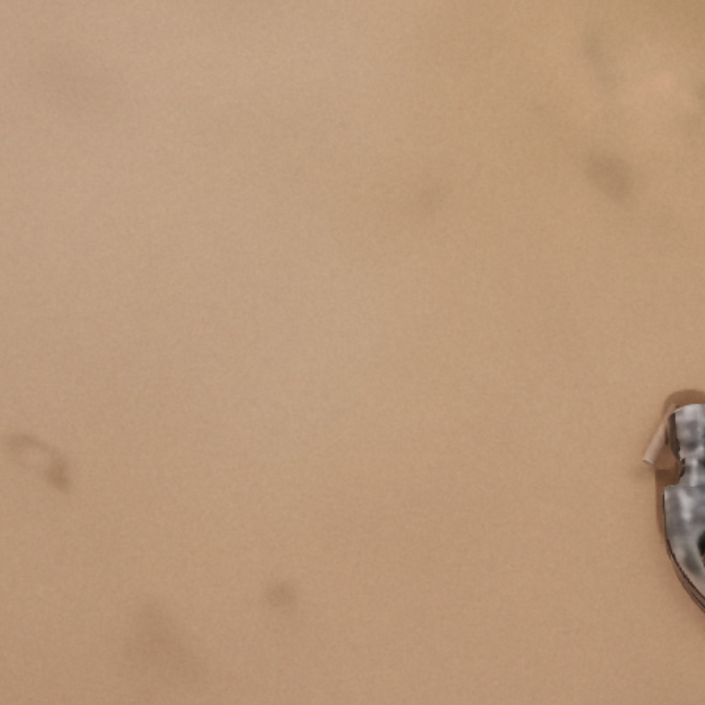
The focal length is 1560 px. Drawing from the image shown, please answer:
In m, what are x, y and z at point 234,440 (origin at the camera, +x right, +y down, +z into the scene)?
(-0.055, 0.041, 0.745)

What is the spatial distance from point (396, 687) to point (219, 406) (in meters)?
0.167

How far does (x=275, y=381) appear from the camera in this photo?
755mm

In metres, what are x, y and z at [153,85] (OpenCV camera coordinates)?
(-0.108, -0.146, 0.861)

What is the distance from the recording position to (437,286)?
757 millimetres

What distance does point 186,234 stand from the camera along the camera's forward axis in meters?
0.808

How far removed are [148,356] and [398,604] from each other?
18.6 cm

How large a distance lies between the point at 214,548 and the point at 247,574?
0.021 metres

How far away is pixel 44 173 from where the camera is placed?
2.789 feet

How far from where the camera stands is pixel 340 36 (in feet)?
2.775

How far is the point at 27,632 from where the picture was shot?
2.378 feet

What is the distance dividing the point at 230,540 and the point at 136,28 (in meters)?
0.319

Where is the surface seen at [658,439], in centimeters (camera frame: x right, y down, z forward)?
(13.6, 3.8, 68.5)

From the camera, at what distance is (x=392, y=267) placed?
76.9cm

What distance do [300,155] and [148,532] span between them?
21.3 centimetres

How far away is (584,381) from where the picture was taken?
71.4cm

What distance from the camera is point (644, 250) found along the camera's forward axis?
29.05 inches
